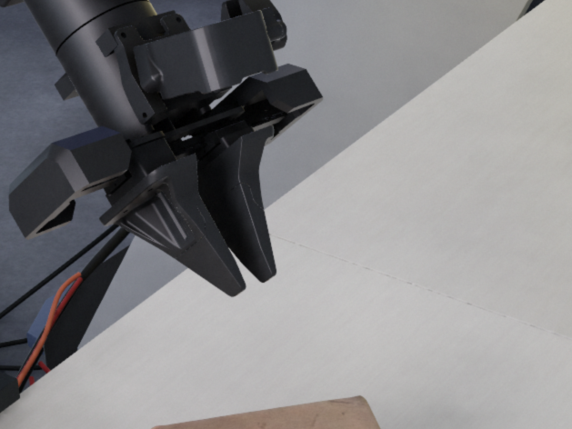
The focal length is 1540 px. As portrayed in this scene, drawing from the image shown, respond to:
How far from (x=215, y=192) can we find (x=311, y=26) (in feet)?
5.600

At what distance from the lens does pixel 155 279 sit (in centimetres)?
186.8

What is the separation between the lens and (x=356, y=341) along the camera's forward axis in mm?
1176

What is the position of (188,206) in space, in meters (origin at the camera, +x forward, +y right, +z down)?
(0.771, -0.049, -0.004)

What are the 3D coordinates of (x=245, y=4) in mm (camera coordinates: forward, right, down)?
(774, -20, -105)

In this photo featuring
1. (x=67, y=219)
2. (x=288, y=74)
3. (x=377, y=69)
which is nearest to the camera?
(x=67, y=219)

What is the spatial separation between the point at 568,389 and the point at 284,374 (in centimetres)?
20.9

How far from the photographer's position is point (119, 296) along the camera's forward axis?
1.837 metres

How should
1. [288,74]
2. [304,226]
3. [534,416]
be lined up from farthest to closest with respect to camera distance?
[304,226] → [534,416] → [288,74]

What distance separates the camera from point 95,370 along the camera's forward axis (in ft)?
3.771

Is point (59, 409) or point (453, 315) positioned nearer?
point (59, 409)

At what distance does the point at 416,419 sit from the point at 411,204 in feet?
0.976

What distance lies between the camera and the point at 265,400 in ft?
3.659

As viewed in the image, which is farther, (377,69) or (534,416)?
(377,69)

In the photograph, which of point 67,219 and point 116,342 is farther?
point 116,342

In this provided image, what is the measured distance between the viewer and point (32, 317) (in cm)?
251.8

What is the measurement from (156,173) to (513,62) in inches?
35.38

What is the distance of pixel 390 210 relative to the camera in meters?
1.338

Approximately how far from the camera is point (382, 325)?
1.193 metres

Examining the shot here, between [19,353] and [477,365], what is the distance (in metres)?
1.410

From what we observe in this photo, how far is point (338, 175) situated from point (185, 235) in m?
0.619

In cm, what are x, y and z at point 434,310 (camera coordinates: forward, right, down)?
(121.0, 11.7, 7.6)

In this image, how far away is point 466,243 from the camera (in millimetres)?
1291
